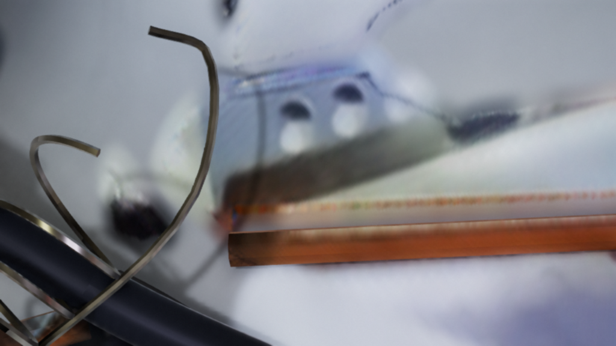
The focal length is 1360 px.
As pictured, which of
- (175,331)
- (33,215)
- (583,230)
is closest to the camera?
(33,215)

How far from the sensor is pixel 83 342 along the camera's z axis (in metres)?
0.33

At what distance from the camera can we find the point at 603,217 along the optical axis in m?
0.33

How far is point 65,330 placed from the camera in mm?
296

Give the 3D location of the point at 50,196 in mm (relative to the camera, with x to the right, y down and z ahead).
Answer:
(-58, 5, 306)

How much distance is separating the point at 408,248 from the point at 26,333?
9.3 centimetres

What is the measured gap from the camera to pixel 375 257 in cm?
33.2

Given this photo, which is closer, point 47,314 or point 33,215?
point 33,215

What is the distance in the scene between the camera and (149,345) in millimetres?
302

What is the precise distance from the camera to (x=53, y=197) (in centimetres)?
30.6

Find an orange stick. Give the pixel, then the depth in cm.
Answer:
(587,236), 32.6 cm

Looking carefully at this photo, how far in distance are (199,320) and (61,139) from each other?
5.3 centimetres

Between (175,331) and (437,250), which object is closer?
(175,331)

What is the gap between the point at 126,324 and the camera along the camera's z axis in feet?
0.98

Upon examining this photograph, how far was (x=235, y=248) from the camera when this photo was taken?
33.4 centimetres

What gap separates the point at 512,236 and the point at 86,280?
10.2cm

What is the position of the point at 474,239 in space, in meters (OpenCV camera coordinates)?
(0.040, 0.016, 0.328)
